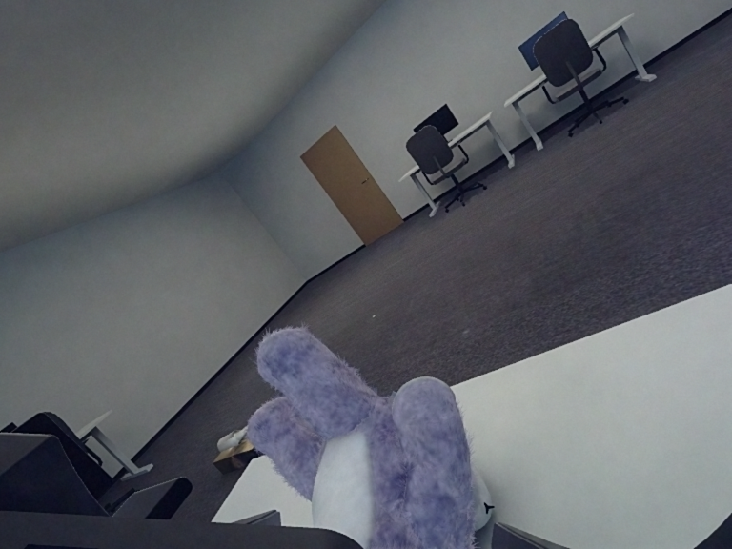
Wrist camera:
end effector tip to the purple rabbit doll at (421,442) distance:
8.4 centimeters
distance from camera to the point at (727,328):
29.2 centimeters
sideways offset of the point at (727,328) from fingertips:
25.3 centimeters to the right
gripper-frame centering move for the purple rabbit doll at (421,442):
2.0 centimeters to the right; 2.8 centimeters down
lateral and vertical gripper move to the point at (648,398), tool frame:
19.0 centimeters to the right; 4.4 centimeters down
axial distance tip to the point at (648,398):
15.0 centimeters
